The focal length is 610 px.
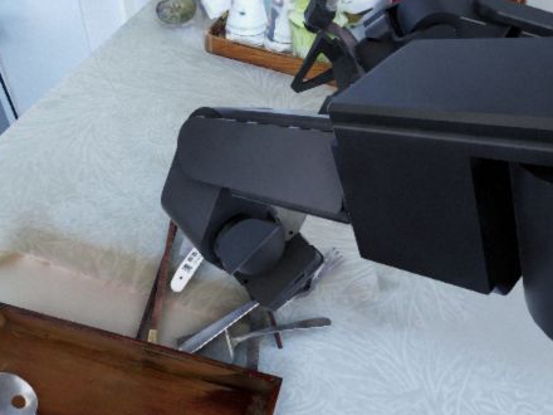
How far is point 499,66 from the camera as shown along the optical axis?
0.272 m

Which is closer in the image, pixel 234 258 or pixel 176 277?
pixel 234 258

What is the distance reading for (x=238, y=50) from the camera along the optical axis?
0.889 m

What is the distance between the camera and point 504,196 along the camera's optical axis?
27.8cm

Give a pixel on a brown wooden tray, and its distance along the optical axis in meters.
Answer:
[216, 40], 0.892 meters

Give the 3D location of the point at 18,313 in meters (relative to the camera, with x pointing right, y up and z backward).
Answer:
(-0.241, -0.099, -0.562)

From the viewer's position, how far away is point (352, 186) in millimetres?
308

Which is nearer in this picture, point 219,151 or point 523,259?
point 523,259

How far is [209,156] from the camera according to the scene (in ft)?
1.322

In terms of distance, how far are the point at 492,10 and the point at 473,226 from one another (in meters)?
0.451

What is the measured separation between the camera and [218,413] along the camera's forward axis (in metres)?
0.528

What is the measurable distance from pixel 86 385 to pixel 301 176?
1.054ft

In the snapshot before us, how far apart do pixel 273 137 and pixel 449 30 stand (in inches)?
14.09

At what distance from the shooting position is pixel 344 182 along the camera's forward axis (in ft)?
1.019

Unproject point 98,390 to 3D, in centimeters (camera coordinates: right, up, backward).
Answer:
(-15.8, -16.2, -53.9)

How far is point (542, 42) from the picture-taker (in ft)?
0.921

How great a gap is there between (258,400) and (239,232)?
0.180m

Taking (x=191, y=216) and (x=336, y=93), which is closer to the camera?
(x=191, y=216)

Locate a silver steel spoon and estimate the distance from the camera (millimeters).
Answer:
[5,384], 536 millimeters
